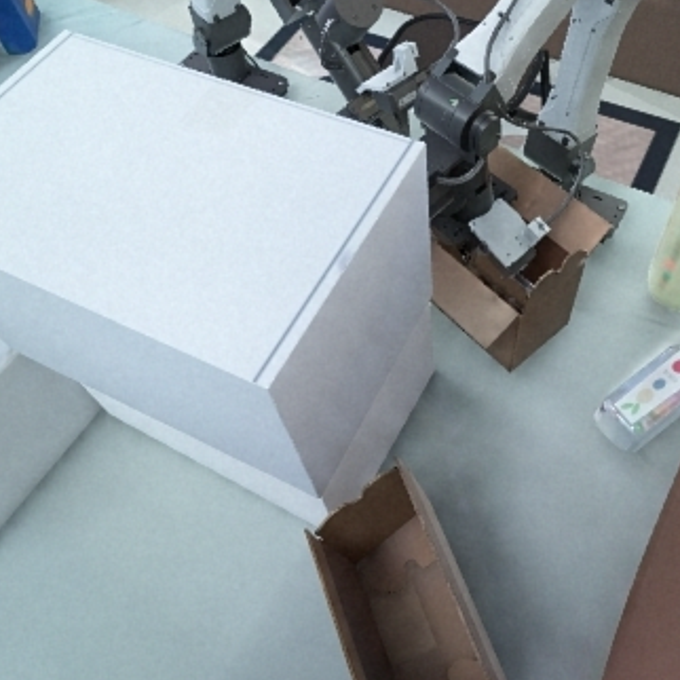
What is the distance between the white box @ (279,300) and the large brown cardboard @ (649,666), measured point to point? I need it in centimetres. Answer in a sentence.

The distance of the white box @ (279,300) from the large brown cardboard @ (649,666) is about 29.3 centimetres.

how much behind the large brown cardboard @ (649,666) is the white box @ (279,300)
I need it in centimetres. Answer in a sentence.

The white box @ (279,300) sits deeper in the scene than the large brown cardboard @ (649,666), by 13.3 centimetres.

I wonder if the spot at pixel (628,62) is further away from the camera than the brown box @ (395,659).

yes

